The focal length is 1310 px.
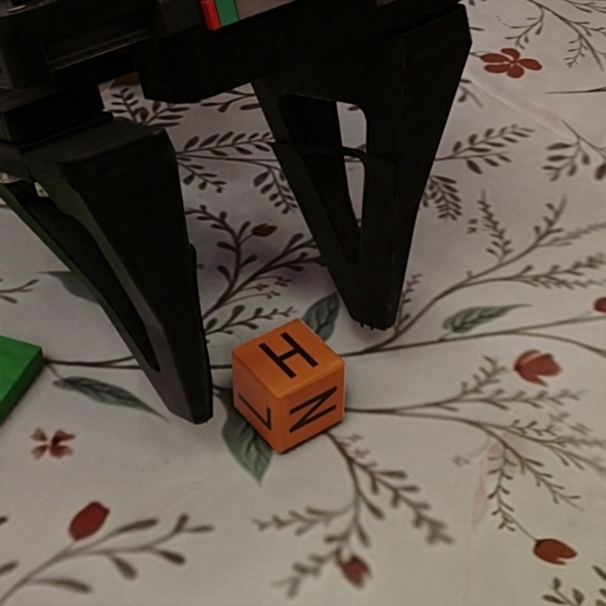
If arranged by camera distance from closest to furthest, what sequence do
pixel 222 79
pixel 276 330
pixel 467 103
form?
pixel 222 79 → pixel 276 330 → pixel 467 103

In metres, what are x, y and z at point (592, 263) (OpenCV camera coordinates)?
(0.080, -0.011, 0.363)

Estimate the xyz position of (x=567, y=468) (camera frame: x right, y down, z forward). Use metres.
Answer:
(0.063, 0.039, 0.308)

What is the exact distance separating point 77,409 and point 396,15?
4.97 inches

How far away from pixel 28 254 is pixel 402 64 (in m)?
0.141

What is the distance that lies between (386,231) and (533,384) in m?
0.063

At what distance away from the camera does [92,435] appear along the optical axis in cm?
31.5

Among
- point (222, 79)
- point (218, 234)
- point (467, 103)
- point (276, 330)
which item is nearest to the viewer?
point (222, 79)

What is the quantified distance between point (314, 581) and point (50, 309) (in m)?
0.111

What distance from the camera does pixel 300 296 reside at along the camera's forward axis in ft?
1.157

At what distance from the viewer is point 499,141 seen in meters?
0.405

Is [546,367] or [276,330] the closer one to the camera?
[276,330]

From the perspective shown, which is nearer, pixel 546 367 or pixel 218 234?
pixel 546 367

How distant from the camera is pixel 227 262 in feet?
1.190

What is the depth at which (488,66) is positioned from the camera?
17.21 inches

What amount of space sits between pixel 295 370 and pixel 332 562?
4.5 cm

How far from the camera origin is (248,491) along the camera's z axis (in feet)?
0.994

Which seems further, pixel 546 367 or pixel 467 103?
pixel 467 103

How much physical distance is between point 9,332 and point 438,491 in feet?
0.395

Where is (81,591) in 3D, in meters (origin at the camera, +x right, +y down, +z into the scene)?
(-0.048, 0.062, 0.282)

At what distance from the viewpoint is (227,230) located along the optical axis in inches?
14.69

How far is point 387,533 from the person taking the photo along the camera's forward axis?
29.4 cm

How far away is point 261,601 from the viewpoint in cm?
28.1
